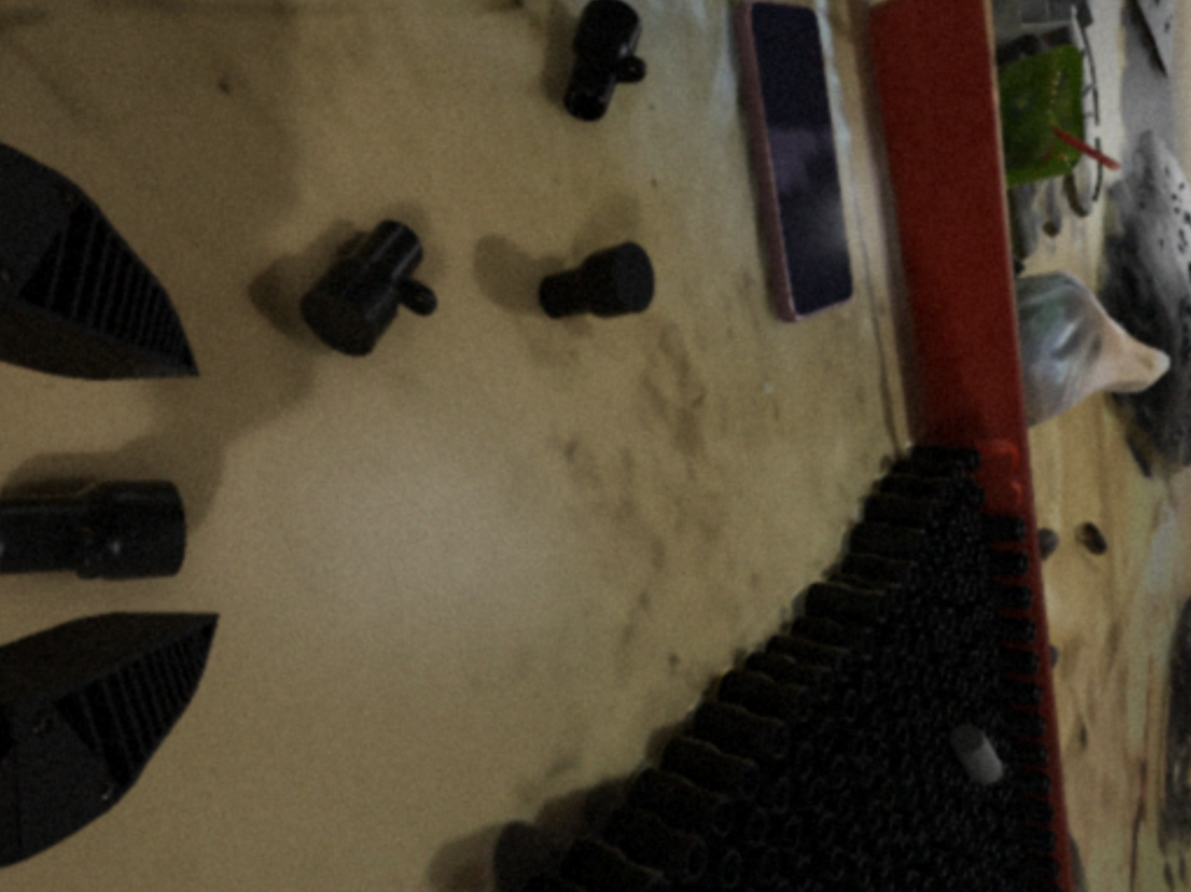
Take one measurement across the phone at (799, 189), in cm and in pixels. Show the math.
Real size ≈ 16.6 cm
Opposite edges: (772, 0), (817, 315)
Apparent size = √((817 − 772)² + (315 − 0)²) = 318 px
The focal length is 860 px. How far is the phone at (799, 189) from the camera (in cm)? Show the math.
Distance from the camera = focal length × real size / apparent size = 860 × 16.6 / 318 = 44.9 cm
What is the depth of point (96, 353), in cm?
14.9
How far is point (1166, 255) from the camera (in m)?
1.134
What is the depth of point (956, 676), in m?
0.590
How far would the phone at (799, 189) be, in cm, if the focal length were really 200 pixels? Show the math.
Distance from the camera = focal length × real size / apparent size = 200 × 16.6 / 318 = 10.4 cm
